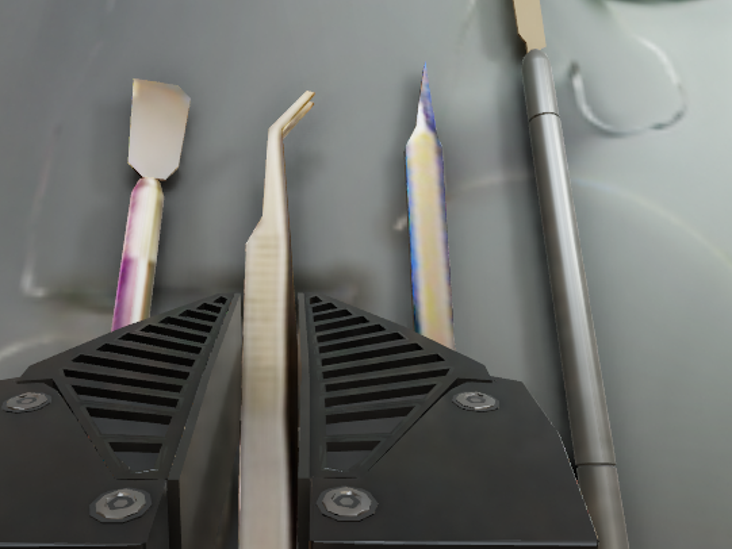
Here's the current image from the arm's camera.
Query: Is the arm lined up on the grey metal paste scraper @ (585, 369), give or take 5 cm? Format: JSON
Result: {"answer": false}
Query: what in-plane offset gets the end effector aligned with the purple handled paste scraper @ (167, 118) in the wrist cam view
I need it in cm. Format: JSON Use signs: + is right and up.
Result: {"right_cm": -2.8, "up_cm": 4.7}
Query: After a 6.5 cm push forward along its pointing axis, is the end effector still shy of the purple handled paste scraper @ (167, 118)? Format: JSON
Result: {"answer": false}
